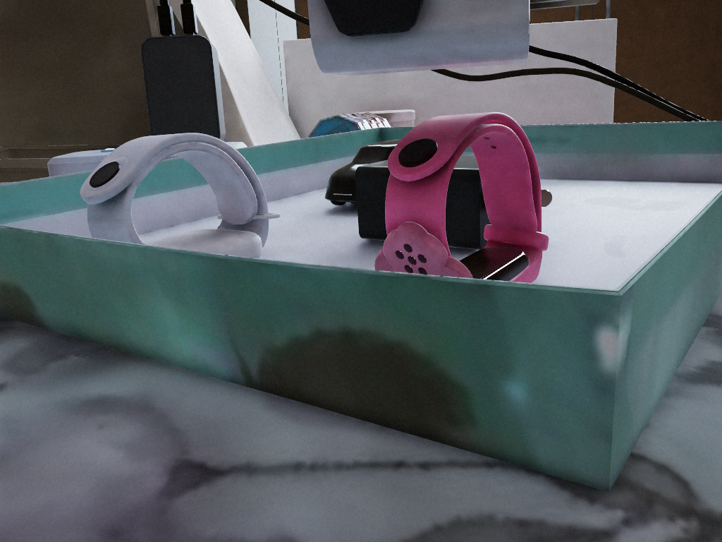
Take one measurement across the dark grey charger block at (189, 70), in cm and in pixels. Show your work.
Actual size ≈ 4.8 cm
Opposite edges: (143, 75), (219, 67)
Size in the image = √((219 - 143)² + (75 - 67)²) = 76 px
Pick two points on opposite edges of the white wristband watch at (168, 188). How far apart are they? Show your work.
Actual size ≈ 6.1 cm
Opposite edges: (87, 178), (266, 200)
Size in the image = √((266 - 87)² + (200 - 178)²) = 180 px
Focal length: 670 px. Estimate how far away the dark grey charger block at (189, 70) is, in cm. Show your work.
Distance from the camera = focal length × actual size / size in the image = 670 × 4.8 / 76 = 42.3 cm
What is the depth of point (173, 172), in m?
0.315
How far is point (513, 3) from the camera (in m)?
0.123
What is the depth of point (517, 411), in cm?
10.5
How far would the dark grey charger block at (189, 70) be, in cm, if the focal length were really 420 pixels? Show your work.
Distance from the camera = focal length × actual size / size in the image = 420 × 4.8 / 76 = 26.5 cm
